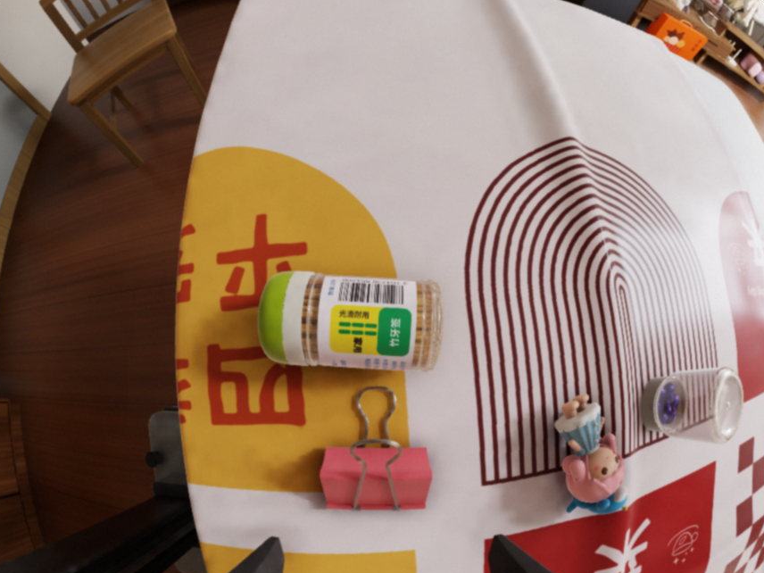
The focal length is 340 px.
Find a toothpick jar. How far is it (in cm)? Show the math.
Pixel: (377, 333)
Opposite edges: (301, 319), (443, 326)
Apparent span = √((443 − 301)² + (326 − 319)²) = 142 px
Physical span ≈ 5.6 cm
Distance = focal length × physical span ÷ apparent span = 340 × 5.6 ÷ 142 = 13.4 cm
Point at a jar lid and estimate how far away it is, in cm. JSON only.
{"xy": [286, 318], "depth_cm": 13.3}
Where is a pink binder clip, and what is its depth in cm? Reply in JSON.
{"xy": [393, 479], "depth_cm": 13.9}
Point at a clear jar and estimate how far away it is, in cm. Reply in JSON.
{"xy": [684, 401], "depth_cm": 12.6}
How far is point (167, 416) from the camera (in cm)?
71.3
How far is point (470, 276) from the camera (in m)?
0.182
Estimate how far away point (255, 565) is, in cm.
7.7
